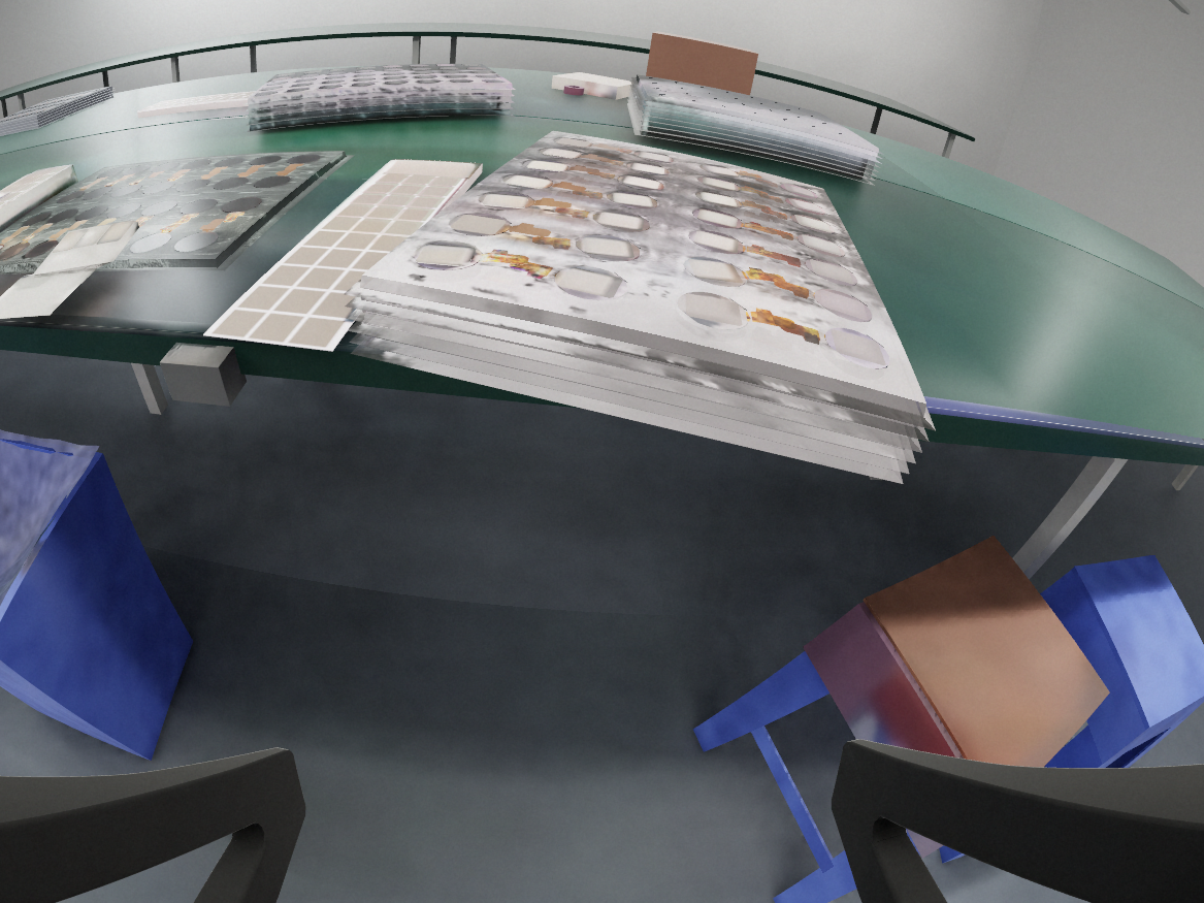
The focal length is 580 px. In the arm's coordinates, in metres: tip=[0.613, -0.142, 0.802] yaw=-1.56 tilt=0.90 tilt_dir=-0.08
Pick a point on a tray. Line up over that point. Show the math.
Tray: at (682, 230)
Where the gripper would land: below the picture
Offset right in the picture: about 0.087 m
Offset up in the picture: about 0.377 m
Picture right, in the arm's axes = (cos(yaw), sin(yaw)) = (cos(-1.56), sin(-1.56)) = (0.011, -1.000)
Picture up, in the arm's axes = (-sin(yaw), cos(yaw)) = (1.000, 0.011)
Move = offset right * picture right + offset up * picture up = 0.087 * (0.011, -1.000) + 0.377 * (1.000, 0.011) = (0.378, -0.083) m
Target = tip + move = (0.613, -0.142) + (0.378, -0.083) = (0.991, -0.225) m
Distance to move = sqrt(0.378^2 + (-0.083)^2) = 0.387 m
Lined up before moving (within 0.02 m)? 0.387 >= 0.02, so no
